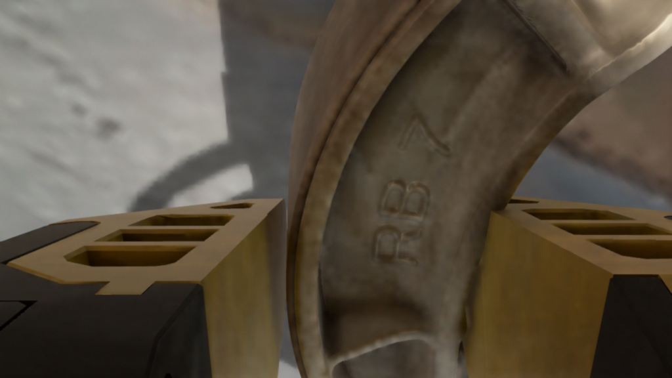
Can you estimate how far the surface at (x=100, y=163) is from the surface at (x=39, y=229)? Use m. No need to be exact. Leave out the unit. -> 0.11
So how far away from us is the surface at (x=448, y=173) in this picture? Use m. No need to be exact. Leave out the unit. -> 0.10
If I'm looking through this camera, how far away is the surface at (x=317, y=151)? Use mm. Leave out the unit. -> 88
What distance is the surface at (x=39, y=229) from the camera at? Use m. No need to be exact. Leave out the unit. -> 0.09
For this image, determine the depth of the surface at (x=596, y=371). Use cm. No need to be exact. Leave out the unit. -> 6
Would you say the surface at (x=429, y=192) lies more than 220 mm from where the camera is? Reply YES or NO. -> NO
